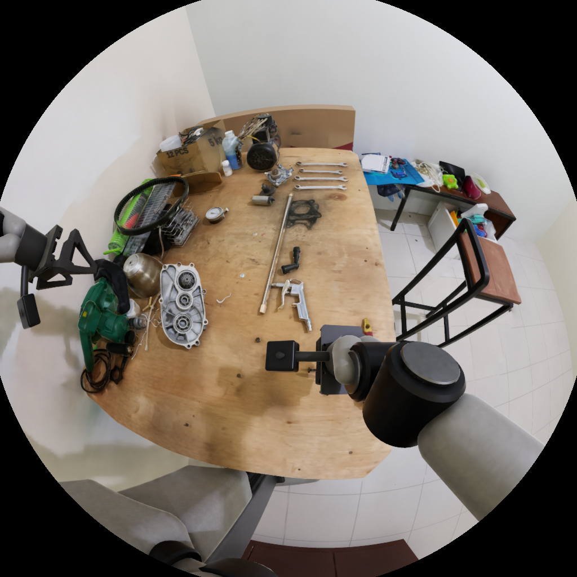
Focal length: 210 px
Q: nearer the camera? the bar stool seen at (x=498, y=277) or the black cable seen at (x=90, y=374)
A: the black cable
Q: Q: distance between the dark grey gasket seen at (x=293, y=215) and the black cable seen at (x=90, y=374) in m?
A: 0.741 m
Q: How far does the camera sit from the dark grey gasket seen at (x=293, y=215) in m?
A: 0.606 m
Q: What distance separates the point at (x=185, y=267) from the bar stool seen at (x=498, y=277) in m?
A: 0.956 m
